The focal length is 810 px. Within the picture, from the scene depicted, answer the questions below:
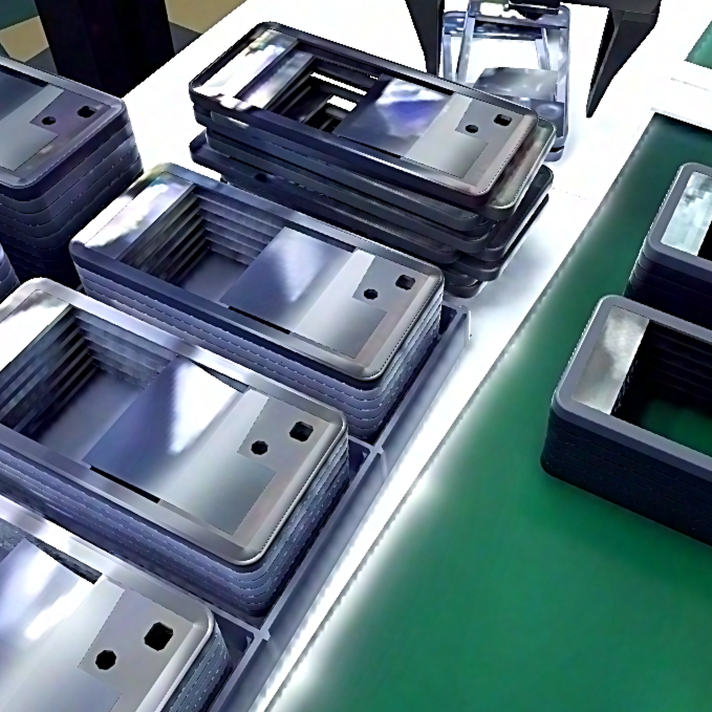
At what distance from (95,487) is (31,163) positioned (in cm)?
16.3

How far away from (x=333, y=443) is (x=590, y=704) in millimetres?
148

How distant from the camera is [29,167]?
37.7cm

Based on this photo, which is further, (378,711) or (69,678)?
(378,711)

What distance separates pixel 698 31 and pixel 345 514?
1.620ft

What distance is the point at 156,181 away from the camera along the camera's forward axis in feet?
1.36

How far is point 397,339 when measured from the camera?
35.3 cm

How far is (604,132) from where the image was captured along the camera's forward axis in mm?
535

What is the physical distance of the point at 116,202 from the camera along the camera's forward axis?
40.5 centimetres

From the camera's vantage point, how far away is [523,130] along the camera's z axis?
397 millimetres

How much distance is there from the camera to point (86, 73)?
1100 mm

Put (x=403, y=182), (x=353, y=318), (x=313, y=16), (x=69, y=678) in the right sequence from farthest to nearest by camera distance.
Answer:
(x=313, y=16), (x=403, y=182), (x=353, y=318), (x=69, y=678)

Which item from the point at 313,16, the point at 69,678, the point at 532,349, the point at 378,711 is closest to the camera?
the point at 69,678

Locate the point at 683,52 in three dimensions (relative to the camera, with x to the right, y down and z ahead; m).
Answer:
(0.241, -0.223, 0.593)

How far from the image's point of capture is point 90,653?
0.27m

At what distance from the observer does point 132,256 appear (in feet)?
1.29

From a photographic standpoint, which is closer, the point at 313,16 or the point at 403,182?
the point at 403,182

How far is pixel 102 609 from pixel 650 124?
47.0cm

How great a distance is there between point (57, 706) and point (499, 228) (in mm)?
286

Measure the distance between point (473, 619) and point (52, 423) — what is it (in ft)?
0.70

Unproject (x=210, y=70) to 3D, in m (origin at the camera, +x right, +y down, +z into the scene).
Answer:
(-0.074, -0.145, 0.423)

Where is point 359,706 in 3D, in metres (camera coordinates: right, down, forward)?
(0.001, 0.139, 0.314)

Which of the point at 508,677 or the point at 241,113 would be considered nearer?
the point at 508,677
